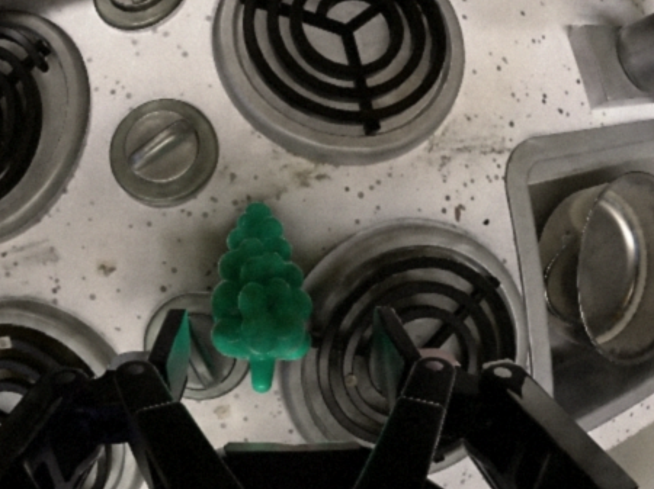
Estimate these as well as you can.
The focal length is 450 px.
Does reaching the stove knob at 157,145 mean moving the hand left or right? Left, that's it.
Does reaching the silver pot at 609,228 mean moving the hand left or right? Right, that's it.
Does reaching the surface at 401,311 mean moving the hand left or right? Right, that's it.
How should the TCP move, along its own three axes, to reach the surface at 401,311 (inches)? Using the gripper's own axes, the move from the fingertips to the surface at 401,311 is 2.3 inches to the right, 0.4 inches down and 1.3 inches forward.
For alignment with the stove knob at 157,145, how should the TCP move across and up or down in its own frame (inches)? The gripper should go 2.1 inches to the left and 2.5 inches up.
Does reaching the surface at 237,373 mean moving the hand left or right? Left, that's it.
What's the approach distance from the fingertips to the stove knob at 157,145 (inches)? 1.9 inches ahead.
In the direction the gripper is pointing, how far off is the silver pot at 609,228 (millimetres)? 126 millimetres from the fingertips.
